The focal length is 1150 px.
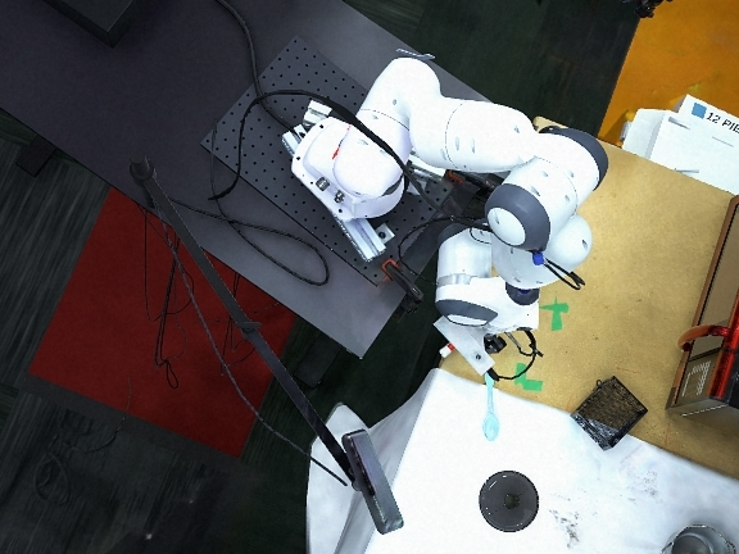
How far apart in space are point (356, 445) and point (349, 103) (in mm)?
789

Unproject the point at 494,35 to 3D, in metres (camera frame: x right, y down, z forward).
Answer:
(0.359, -0.694, 3.325)

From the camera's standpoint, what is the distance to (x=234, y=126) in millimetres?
2317

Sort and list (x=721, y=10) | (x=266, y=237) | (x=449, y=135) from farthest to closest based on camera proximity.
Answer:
(x=721, y=10) → (x=266, y=237) → (x=449, y=135)

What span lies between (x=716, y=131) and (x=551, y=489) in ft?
3.345

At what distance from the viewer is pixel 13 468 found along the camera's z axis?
298.4 cm

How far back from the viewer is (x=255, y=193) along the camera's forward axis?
2307 mm

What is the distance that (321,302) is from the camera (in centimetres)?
227.8

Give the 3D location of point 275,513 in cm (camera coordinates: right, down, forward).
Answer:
(-24.8, 62.2, 302.2)

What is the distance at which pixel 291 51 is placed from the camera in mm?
2361

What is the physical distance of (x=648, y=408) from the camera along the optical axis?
2419 millimetres

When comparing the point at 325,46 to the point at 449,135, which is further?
the point at 325,46

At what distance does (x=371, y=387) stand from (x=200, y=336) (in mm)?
479

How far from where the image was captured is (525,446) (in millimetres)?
2380

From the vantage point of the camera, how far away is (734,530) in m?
2.387

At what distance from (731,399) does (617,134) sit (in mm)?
1321

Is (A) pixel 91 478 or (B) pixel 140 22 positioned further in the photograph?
(A) pixel 91 478
